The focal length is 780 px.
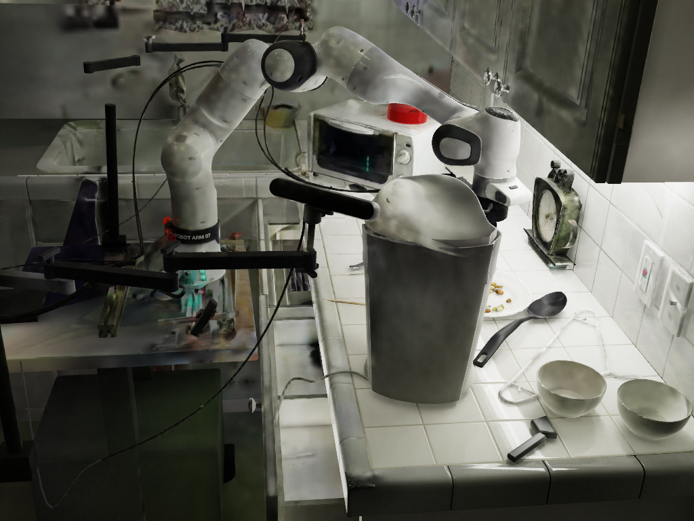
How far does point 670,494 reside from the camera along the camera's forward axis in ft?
4.202

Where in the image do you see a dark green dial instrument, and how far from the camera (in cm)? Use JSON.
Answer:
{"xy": [549, 203], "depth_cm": 189.1}

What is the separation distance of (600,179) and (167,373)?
63.54 inches

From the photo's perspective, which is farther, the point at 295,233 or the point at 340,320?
the point at 295,233

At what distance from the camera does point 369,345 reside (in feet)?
4.542

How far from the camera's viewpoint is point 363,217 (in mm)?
1154

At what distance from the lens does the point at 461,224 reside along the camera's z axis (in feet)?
4.194

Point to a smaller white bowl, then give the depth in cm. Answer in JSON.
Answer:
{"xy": [554, 382], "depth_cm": 142.7}

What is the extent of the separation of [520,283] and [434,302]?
1.786ft

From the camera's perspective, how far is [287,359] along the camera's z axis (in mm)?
1812

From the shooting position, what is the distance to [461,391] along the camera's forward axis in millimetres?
1390

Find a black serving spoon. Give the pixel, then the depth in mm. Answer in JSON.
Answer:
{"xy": [556, 304], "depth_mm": 1697}

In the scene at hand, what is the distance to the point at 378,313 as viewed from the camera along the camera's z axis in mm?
1320

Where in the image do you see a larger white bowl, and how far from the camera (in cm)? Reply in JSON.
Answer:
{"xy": [662, 405], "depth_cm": 137.2}

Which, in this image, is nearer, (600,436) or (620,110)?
(620,110)

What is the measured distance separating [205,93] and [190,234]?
34.2 centimetres

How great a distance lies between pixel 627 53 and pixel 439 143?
0.673 metres

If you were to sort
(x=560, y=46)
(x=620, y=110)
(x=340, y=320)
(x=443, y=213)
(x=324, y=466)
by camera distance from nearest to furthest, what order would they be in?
(x=620, y=110) → (x=560, y=46) → (x=443, y=213) → (x=324, y=466) → (x=340, y=320)

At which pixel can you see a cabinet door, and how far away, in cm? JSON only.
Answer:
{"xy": [554, 82], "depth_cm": 116.5}

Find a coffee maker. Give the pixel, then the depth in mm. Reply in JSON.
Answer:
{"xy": [442, 232], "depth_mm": 1253}

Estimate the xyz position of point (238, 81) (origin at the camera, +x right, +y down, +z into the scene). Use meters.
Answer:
(-0.238, -0.395, 1.730)

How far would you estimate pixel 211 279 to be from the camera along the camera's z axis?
195.8 cm

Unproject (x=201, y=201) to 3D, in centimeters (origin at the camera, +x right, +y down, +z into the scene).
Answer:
(-34.6, -13.9, 186.6)
